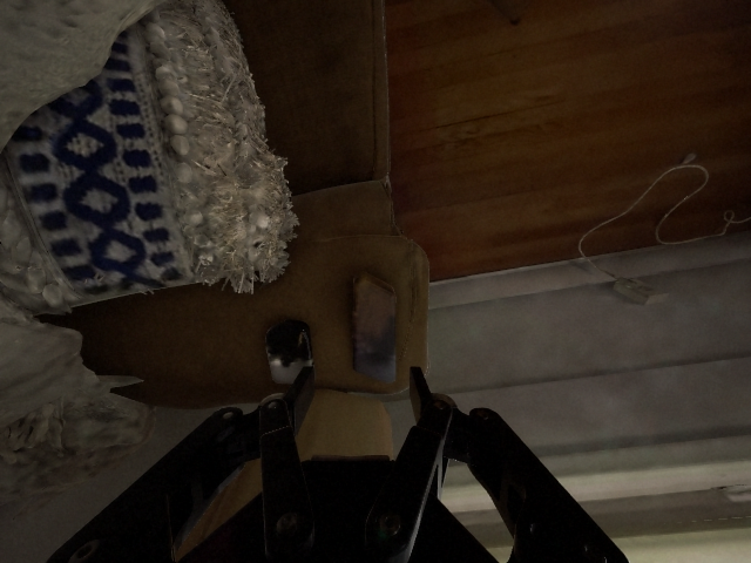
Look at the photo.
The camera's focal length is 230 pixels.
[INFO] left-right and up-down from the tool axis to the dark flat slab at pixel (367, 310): right: 0.2 centimetres / up: 2.9 centimetres
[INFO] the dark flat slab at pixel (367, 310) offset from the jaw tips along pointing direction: 6.8 centimetres
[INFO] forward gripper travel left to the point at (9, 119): 1.9 centimetres
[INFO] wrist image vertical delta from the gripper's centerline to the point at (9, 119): up: 17.7 centimetres
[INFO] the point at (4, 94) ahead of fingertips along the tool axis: 1.8 centimetres
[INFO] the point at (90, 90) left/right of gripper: left
